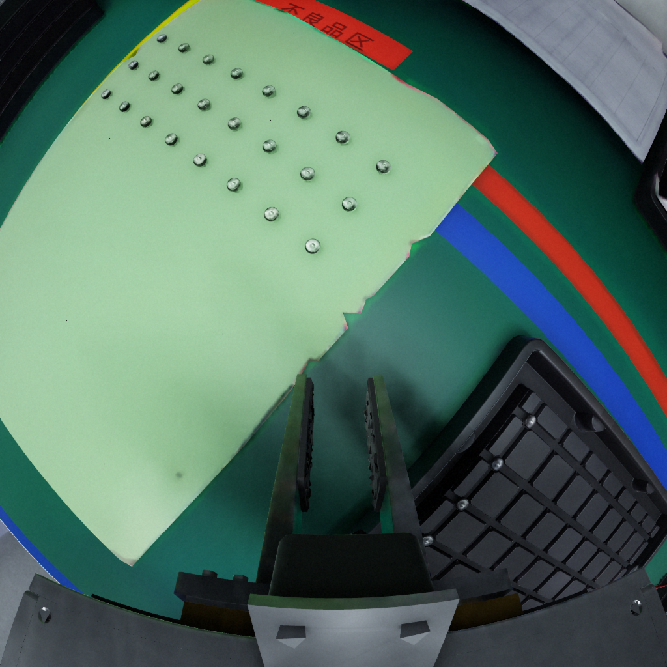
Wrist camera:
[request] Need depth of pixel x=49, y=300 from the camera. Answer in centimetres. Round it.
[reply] 19 centimetres
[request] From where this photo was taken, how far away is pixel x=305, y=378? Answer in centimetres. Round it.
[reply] 14 centimetres
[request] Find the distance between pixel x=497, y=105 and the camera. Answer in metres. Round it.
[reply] 0.19 metres
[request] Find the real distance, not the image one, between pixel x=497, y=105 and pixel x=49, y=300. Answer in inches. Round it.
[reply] 14 inches
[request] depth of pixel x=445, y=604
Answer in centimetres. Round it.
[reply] 3 centimetres
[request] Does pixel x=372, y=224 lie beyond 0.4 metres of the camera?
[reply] no
